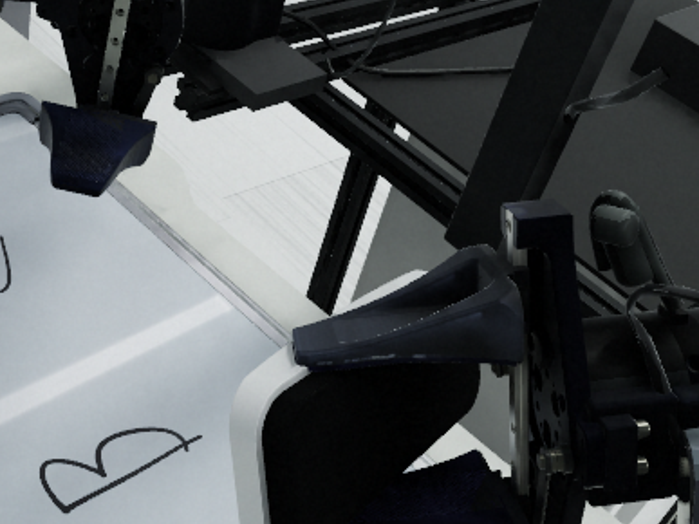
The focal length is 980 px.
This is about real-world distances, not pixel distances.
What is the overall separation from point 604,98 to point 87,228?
1.515ft

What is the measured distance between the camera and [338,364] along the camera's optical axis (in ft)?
1.030

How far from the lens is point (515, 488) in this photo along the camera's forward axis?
0.350 metres

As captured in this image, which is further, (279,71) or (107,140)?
(279,71)

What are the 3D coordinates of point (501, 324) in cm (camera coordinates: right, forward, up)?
(4.7, 30.4, -1.9)

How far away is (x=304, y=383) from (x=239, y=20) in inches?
24.08

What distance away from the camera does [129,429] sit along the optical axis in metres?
0.577

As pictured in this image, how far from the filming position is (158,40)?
473mm

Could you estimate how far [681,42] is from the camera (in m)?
1.107

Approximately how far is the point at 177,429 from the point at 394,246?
2.011 ft

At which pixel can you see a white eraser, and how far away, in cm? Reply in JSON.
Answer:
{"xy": [380, 414], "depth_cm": 33.7}

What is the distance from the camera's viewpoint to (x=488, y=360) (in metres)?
0.309

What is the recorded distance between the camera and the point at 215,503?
1.820ft

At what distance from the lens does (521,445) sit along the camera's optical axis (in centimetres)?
34.5

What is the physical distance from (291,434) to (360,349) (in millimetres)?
36

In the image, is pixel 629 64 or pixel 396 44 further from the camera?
pixel 629 64

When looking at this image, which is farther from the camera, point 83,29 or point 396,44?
point 396,44

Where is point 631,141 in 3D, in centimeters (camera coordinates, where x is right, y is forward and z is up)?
(29.6, 103.5, 12.7)
